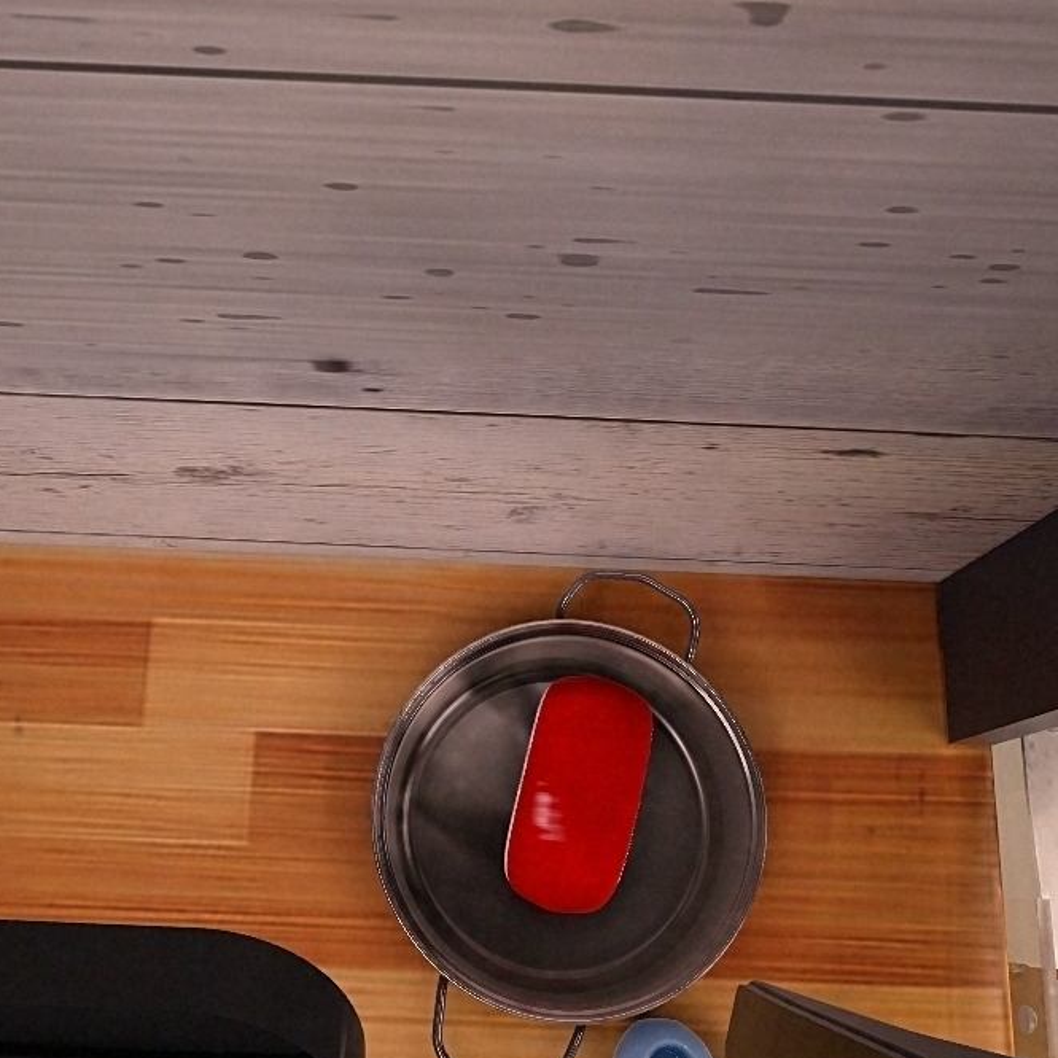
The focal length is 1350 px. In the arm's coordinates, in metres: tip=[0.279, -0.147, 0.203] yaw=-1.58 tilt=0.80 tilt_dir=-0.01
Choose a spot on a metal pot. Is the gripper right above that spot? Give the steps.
Metal pot: at (470, 925)
Going straight down, the gripper lands at: (416, 945)
Error right in the image ≈ 0.014 m
Error up in the image ≈ 0.006 m
Image right, in the arm's axes = (cos(yaw), sin(yaw)) = (cos(-1.58), sin(-1.58)) = (-0.009, -1.000)
Image up, in the arm's axes = (-sin(yaw), cos(yaw)) = (1.000, -0.009)
Move = error right · image right + error up · image up = 0.014 · (-0.009, -1.000) + 0.006 · (1.000, -0.009) = (0.006, -0.014) m
New position = tip + move = (0.279, -0.147) + (0.006, -0.014) = (0.285, -0.161) m
Length of the move = √(0.006² + (-0.014)²) = 0.015 m
Lined up (within 0.02 m)? 0.015 < 0.02, so yes
